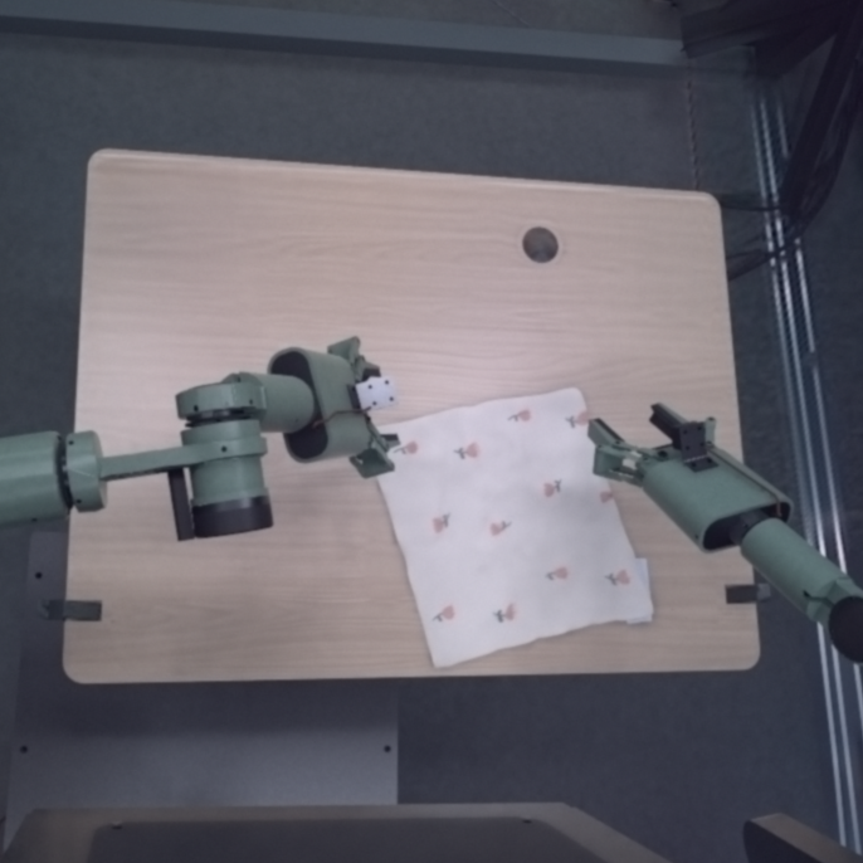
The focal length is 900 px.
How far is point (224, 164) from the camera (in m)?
1.07
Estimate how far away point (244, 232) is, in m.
1.06
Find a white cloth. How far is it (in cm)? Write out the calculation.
Pixel: (473, 526)
Endpoints: (483, 402), (539, 637)
Apparent span = sqrt((539 - 483)^2 + (637 - 402)^2) = 242 px
Real span: about 27.6 cm
Distance from the camera = focal length * real span / apparent span = 900 * 27.6 / 242 = 102.6 cm
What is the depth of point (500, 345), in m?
1.09
